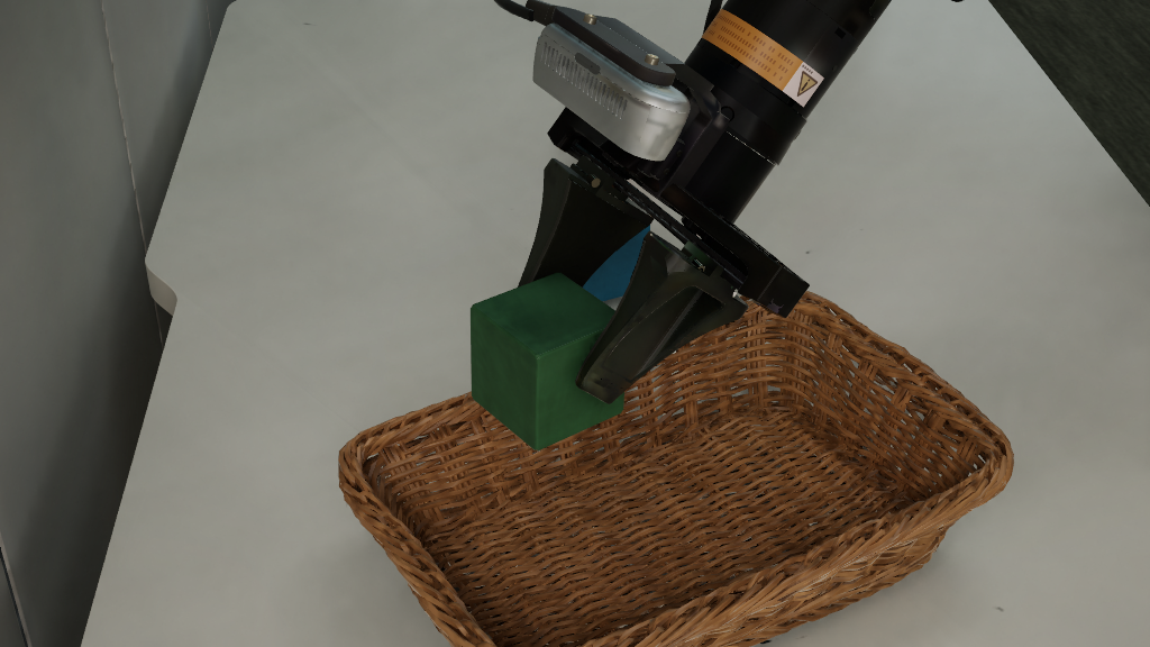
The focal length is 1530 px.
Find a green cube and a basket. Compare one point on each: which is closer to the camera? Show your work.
Green cube: at (538, 367), depth ≈ 63.2 cm
Basket: at (912, 513), depth ≈ 71.1 cm
Comparison: 63.2 < 71.1
Closer to the camera: green cube
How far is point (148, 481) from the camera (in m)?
0.83
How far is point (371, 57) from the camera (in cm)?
130.1
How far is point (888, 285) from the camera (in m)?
0.99
